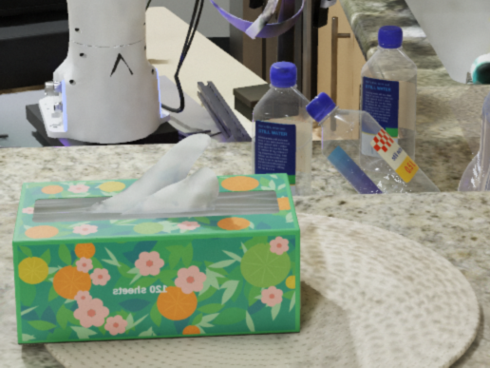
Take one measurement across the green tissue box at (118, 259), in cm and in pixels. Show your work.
True size: about 22.5 cm
Opposite edges: (13, 264), (299, 252)
Size in pixels = sqrt((299 - 13)^2 + (264 - 252)^2) = 286 px
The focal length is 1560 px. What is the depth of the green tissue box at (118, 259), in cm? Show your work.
Distance from the camera = focal length * true size / size in pixels = 1560 * 22.5 / 286 = 122.7 cm
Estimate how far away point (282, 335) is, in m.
1.259
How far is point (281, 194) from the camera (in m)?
1.303
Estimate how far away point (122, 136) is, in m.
2.230
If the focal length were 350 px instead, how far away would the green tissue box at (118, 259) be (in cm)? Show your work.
Distance from the camera = focal length * true size / size in pixels = 350 * 22.5 / 286 = 27.5 cm
